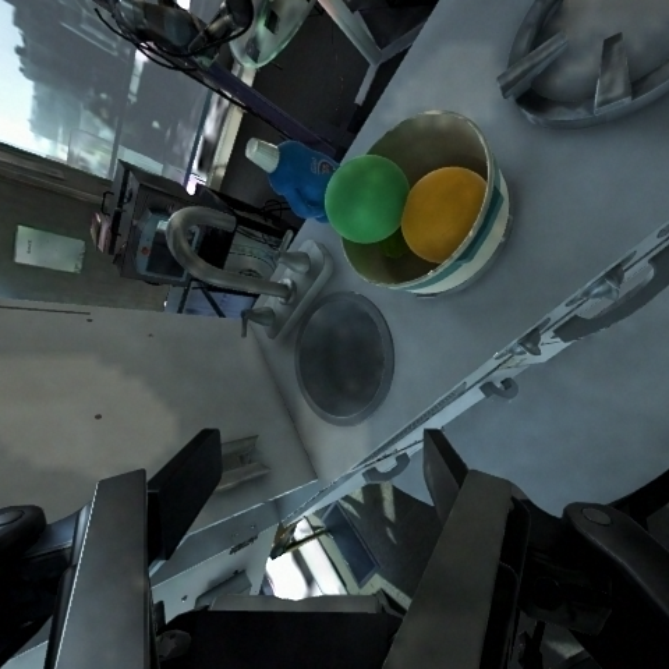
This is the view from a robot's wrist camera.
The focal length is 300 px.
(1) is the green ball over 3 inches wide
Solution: nope
